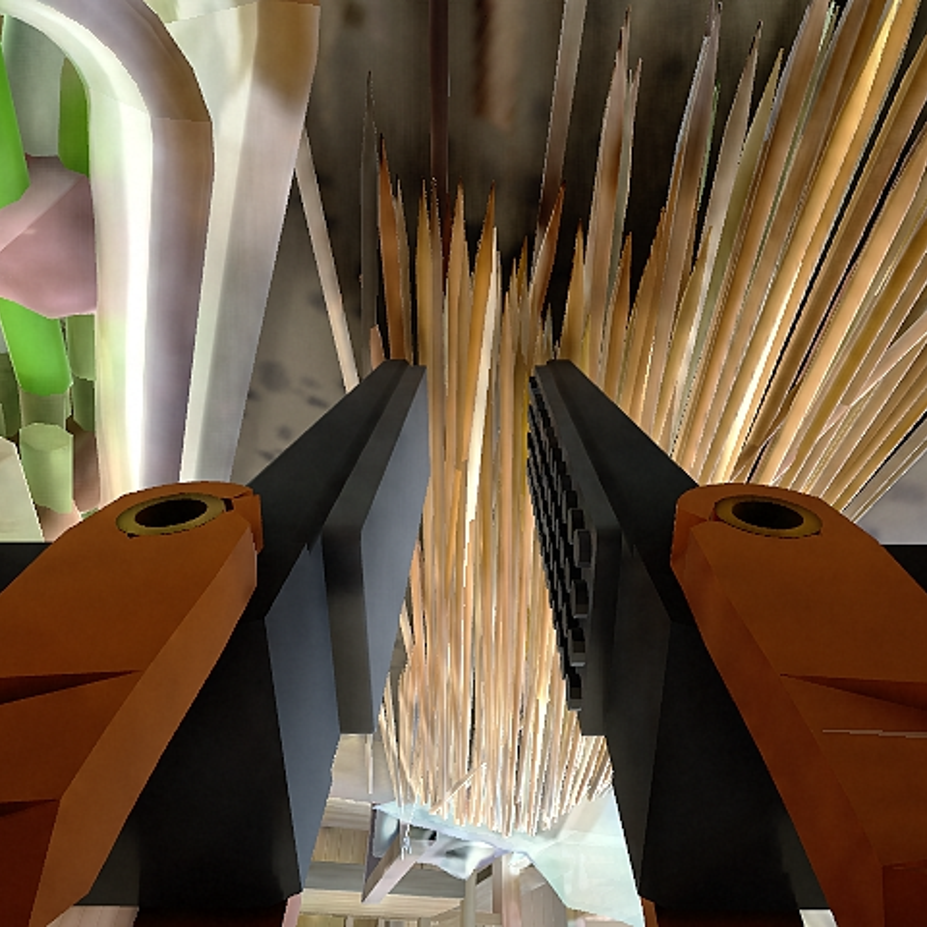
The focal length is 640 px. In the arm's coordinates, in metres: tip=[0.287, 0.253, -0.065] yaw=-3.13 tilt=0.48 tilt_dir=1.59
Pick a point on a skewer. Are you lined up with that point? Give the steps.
Skewer: pixel (437, 344)
Where the gripper would land: (477, 384)
Gap right in the picture ≈ -0.007 m
Gap up in the picture ≈ 0.008 m
Picture right, in the arm's axes = (cos(yaw), sin(yaw)) = (cos(-3.13), sin(-3.13)) = (-1.000, -0.012)
Picture up, in the arm's axes = (-sin(yaw), cos(yaw)) = (0.012, -1.000)
Move = gap right · picture right + gap up · picture up = -0.007 · (-1.000, -0.012) + 0.008 · (0.012, -1.000) = (0.007, -0.008) m
Goal = tip + move = (0.287, 0.253) + (0.007, -0.008) = (0.294, 0.245) m
Distance to move = √(0.007² + (-0.008)²) = 0.011 m
Lined up (within 0.02 m)? 0.011 < 0.02, so yes
